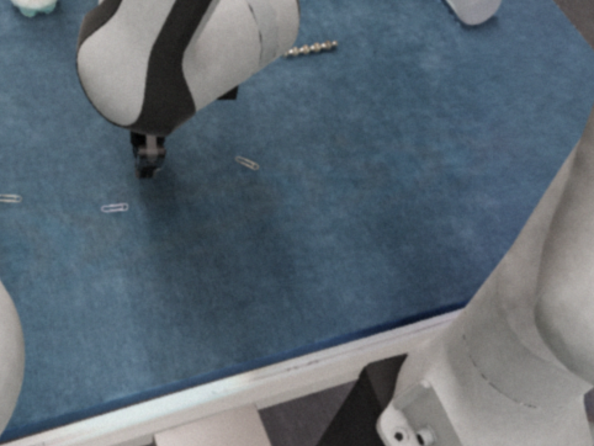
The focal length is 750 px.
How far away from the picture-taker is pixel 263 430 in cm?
71.8

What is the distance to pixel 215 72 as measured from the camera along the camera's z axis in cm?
52.2

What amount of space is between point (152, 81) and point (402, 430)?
398 millimetres

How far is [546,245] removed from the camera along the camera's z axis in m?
0.43

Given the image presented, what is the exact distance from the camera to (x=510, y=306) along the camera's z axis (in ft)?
1.77

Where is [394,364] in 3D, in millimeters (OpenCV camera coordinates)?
(94, 135, 734)

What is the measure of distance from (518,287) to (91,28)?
344 mm

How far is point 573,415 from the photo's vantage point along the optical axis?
62.0cm

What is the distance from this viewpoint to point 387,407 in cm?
70.4

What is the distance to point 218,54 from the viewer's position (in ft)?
1.70

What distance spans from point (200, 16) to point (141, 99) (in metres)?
0.08

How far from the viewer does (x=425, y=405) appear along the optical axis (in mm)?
659

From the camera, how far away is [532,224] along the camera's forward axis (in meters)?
0.54

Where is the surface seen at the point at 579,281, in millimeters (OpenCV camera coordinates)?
(142, 29, 384)

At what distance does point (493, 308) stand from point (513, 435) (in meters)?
0.12

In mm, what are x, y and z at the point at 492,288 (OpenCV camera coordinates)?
(144, 48, 564)

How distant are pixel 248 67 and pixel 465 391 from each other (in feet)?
1.02
